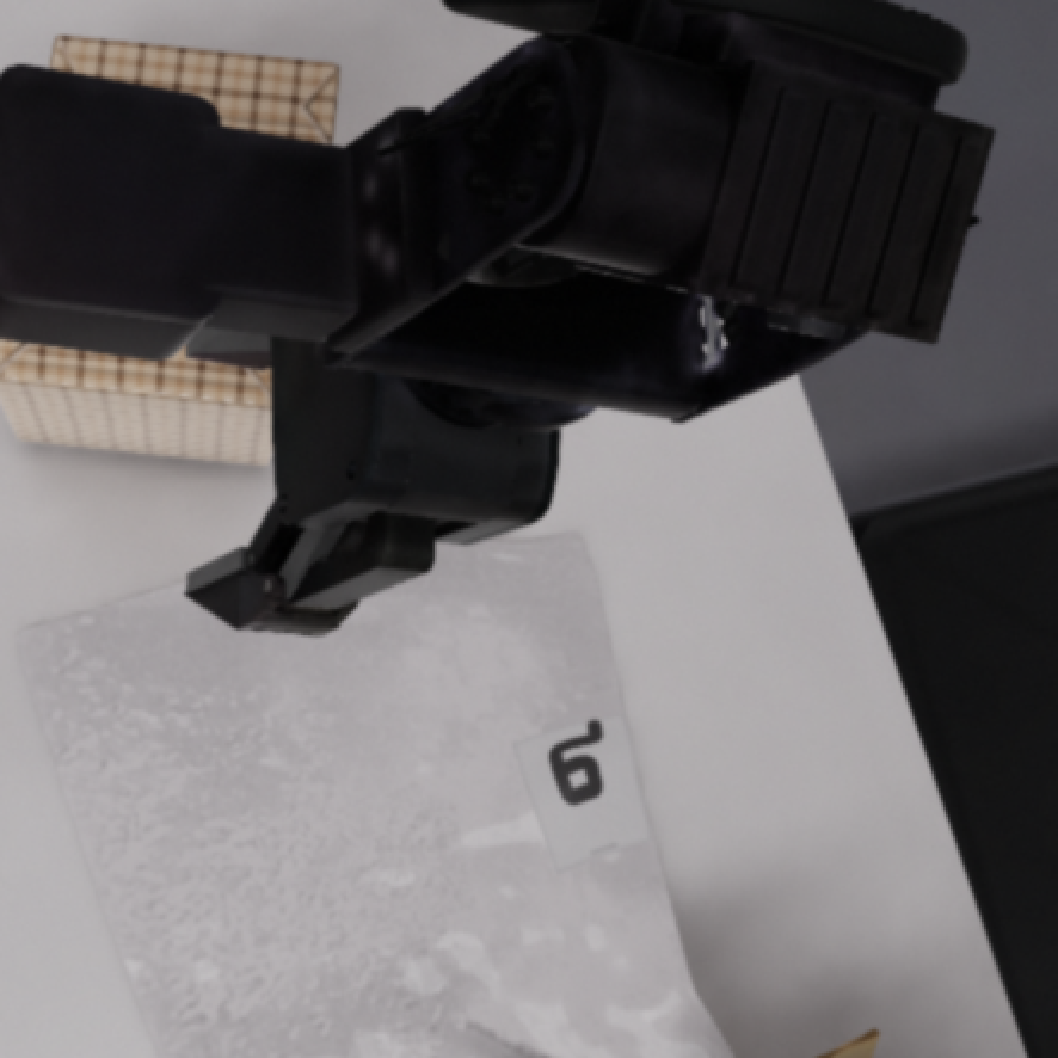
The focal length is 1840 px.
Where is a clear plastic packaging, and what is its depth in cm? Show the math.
Location: (364, 1028)
Edges: (124, 965), (642, 793)
Size in the image = sqrt((642 - 124)^2 + (965 - 793)^2) = 546 px
Physical size: about 21.0 cm
Depth = focal length * physical size / size in the image = 1840 * 21.0 / 546 = 70.8 cm
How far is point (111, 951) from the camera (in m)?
0.704
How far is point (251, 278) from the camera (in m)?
0.358
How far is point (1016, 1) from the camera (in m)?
1.626
